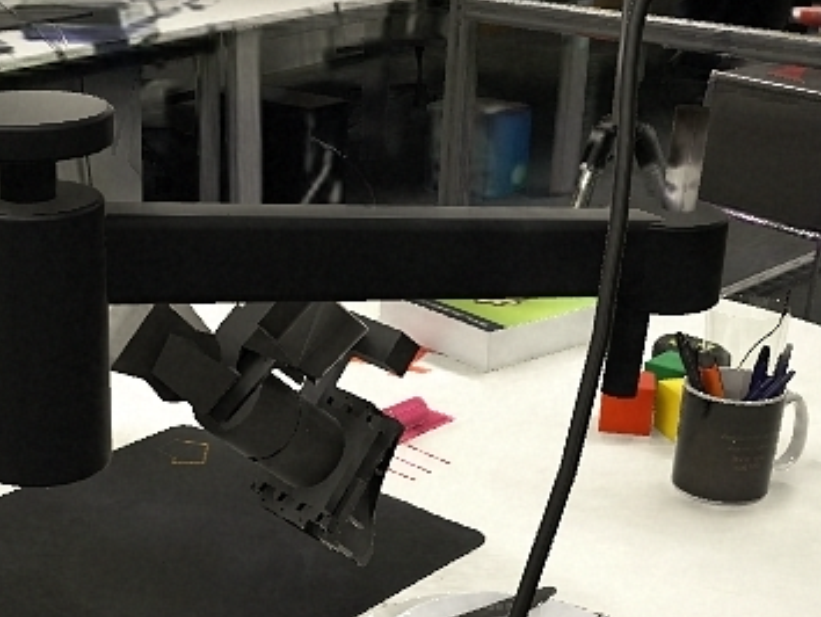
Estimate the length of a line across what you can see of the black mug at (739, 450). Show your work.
Actual size ≈ 13.0 cm
Edges: (732, 505), (750, 369)
Size in the image = sqrt((750 - 732)^2 + (505 - 369)^2) = 137 px
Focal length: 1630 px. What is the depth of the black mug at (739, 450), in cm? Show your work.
Distance from the camera = focal length * actual size / size in the image = 1630 * 13.0 / 137 = 154.7 cm
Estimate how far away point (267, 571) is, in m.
1.339
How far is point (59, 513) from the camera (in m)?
1.441
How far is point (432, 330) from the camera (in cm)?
181.5
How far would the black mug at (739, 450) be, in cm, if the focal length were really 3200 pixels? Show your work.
Distance from the camera = focal length * actual size / size in the image = 3200 * 13.0 / 137 = 303.6 cm
